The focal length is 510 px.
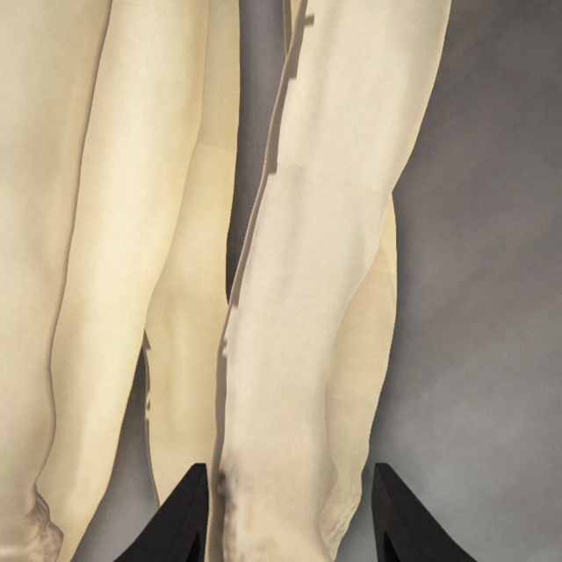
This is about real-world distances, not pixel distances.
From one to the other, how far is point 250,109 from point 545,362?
13.5cm

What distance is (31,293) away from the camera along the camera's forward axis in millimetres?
128

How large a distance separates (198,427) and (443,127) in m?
0.13

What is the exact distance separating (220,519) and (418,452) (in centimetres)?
7.6

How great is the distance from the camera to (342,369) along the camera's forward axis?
153mm

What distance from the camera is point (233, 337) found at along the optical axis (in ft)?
0.43

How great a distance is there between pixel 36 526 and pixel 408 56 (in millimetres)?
157

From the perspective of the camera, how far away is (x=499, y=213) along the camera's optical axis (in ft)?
0.59

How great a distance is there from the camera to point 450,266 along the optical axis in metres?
0.18

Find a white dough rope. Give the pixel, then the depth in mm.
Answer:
(262, 435), 130 mm

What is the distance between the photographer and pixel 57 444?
14.8 cm

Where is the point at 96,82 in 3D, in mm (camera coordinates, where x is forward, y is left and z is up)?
(142, 51, 55)

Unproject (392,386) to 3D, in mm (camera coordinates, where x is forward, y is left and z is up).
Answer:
(176, -38, -36)

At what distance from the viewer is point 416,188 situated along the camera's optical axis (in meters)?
0.18

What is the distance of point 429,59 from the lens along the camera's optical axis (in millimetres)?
129

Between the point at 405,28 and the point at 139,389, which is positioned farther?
the point at 139,389

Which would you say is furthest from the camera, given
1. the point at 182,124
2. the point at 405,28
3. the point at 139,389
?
the point at 139,389

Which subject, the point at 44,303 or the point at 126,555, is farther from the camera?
the point at 44,303
